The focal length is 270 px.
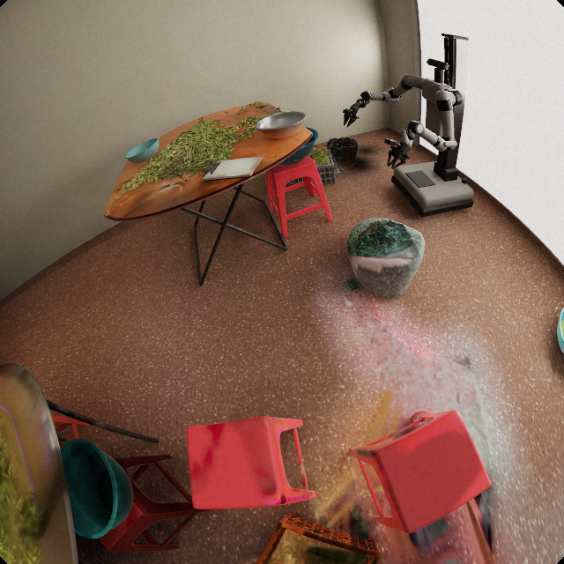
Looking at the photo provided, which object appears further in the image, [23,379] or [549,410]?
[549,410]

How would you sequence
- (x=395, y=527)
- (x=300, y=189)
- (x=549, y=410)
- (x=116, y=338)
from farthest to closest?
(x=300, y=189), (x=116, y=338), (x=549, y=410), (x=395, y=527)

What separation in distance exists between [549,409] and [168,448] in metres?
1.932

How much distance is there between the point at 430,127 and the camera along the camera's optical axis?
4.455ft

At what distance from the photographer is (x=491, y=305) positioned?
3.916 ft

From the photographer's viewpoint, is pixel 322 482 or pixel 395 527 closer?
pixel 395 527

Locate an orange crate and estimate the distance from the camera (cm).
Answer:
(322, 530), 72.5 cm

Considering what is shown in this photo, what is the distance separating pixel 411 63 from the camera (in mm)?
1750

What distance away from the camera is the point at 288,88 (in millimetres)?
2115

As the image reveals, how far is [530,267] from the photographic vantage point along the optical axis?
124.6 cm

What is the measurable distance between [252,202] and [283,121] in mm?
1026

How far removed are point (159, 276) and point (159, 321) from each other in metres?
0.410

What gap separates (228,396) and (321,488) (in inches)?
24.47

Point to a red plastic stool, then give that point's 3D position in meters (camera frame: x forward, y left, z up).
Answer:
(426, 473), at (0.515, -0.380, -0.502)

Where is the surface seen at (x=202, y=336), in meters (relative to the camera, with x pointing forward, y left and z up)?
(1.480, 0.454, -0.309)

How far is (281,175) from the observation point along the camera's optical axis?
5.005ft

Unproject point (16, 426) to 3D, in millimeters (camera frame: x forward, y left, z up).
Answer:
(515, 921, -502)

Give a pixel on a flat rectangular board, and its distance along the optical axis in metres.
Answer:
[246, 165], 0.982 metres

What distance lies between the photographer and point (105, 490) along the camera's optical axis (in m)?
0.601

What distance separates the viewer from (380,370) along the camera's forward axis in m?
1.161
